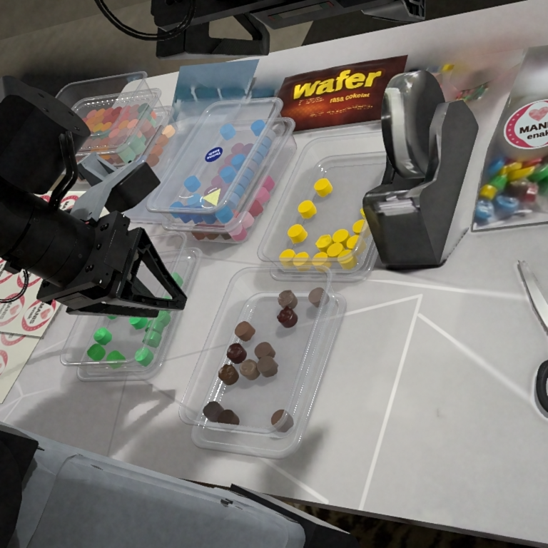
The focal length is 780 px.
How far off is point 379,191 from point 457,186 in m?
0.091

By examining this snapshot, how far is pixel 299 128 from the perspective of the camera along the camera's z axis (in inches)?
37.11

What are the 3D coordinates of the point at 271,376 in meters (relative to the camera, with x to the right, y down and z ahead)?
(-0.002, 0.095, 0.724)

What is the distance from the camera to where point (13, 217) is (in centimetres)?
58.9

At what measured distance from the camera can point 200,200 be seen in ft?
2.778

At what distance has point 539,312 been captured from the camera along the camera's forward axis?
2.082 feet

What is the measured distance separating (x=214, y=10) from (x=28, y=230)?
0.290 meters

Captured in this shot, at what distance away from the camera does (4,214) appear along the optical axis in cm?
58.5

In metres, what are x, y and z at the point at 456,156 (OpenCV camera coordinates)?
(0.177, -0.114, 0.754)

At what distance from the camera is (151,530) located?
0.346 m

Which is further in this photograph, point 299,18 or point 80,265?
point 80,265

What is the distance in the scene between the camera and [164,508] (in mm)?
350

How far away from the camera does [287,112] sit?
3.158ft

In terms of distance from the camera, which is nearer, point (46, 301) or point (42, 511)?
point (42, 511)

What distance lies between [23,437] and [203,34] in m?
0.250

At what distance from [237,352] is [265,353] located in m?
0.034

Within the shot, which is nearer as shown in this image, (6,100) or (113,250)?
(6,100)
